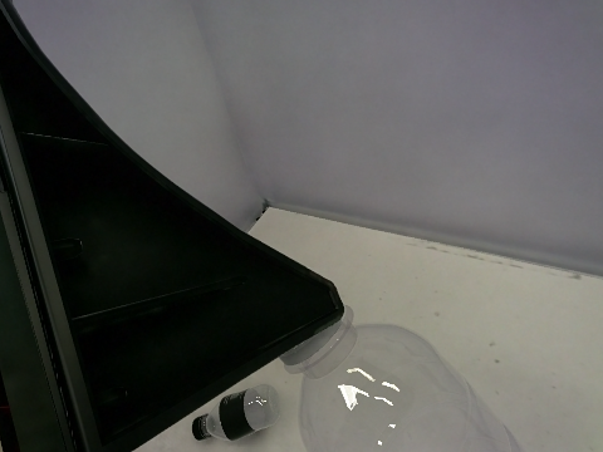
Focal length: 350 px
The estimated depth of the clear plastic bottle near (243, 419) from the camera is 49.3 cm.
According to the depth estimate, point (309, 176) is 80.1 cm from the camera.
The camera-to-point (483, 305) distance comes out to 60.6 cm.
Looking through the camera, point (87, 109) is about 8.0 cm away.
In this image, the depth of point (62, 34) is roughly 49.1 cm.
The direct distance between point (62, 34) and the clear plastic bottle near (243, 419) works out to 60.5 cm.
